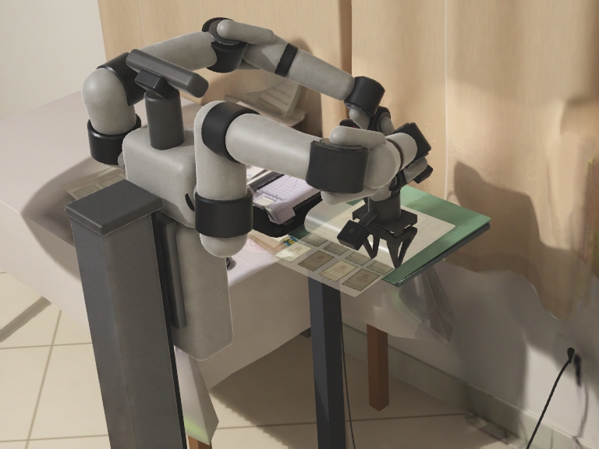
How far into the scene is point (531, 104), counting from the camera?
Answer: approx. 2.73 meters
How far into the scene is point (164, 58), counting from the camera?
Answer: approx. 2.11 meters
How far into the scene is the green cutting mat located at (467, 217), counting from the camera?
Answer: approx. 2.43 meters
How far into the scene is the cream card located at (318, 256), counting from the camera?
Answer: approx. 2.32 meters
